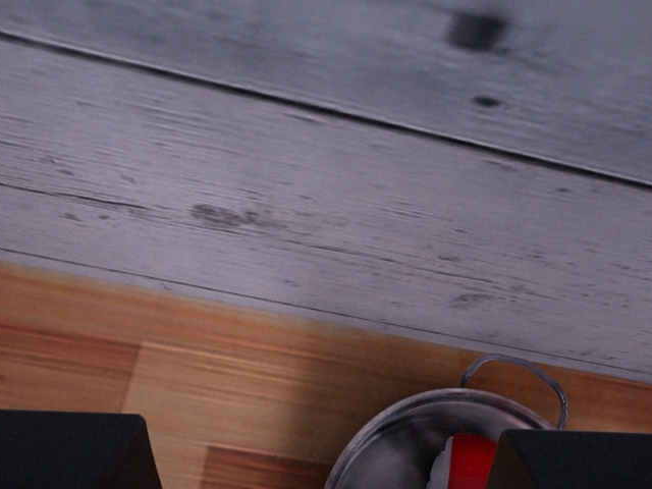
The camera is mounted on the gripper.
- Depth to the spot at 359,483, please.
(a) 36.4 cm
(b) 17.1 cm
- (b)
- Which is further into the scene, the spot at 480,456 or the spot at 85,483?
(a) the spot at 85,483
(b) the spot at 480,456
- (b)
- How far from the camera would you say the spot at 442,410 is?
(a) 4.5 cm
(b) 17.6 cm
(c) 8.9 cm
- (b)
